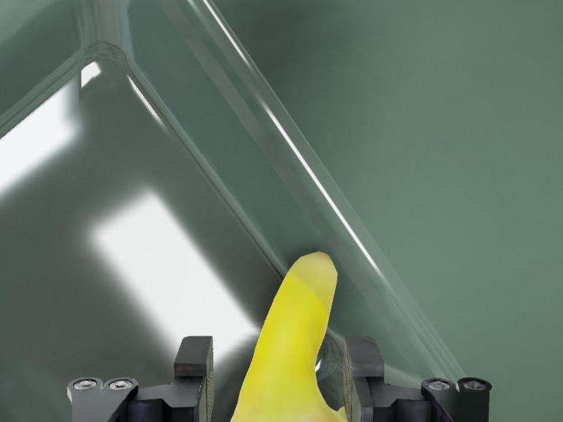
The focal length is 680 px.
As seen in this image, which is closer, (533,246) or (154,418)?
(154,418)

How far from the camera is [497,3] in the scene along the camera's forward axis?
0.664 feet

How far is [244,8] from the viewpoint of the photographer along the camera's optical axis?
0.18 metres

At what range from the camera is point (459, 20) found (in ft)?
0.66

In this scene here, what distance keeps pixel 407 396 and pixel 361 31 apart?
101 millimetres

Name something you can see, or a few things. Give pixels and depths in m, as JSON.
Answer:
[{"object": "yellow mushroom", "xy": [284, 347], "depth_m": 0.180}]

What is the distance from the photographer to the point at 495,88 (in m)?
0.21

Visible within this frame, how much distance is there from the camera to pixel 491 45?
20.4 cm

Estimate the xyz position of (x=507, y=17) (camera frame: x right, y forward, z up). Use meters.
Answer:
(0.068, 0.204, 0.058)

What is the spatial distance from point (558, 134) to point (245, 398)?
126 mm

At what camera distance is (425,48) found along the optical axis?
0.649ft

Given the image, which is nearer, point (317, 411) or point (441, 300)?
point (317, 411)

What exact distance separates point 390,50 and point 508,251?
7.3 centimetres

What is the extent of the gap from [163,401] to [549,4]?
0.529 feet

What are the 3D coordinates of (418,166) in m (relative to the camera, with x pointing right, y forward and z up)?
(0.040, 0.201, 0.013)

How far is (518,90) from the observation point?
0.21 meters

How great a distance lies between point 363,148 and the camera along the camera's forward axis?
7.70 inches

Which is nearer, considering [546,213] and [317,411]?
[317,411]
